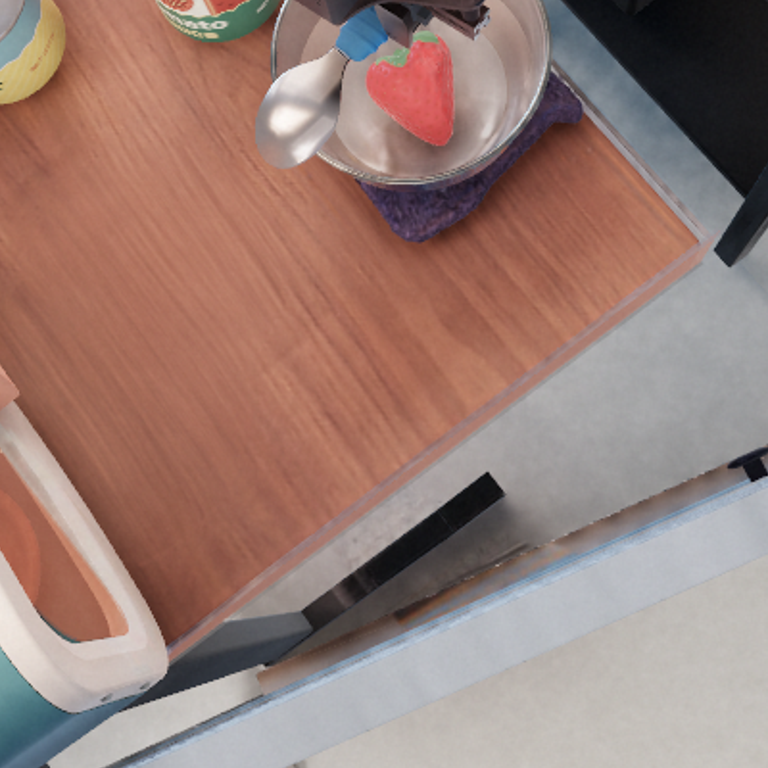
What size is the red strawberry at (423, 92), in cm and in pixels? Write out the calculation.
Real span ≈ 4.4 cm
Edge pixels: (395, 51), (451, 134)
Span in the image = √((451 - 395)² + (134 - 51)²) = 100 px
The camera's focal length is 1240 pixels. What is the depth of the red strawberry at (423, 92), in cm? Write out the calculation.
Depth = focal length · real span / span in the image = 1240 · 4.4 / 100 = 54.6 cm
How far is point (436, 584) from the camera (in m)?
1.226
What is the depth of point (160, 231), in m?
0.590
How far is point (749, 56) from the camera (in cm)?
111.0
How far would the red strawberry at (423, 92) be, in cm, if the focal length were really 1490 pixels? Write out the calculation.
Depth = focal length · real span / span in the image = 1490 · 4.4 / 100 = 65.6 cm
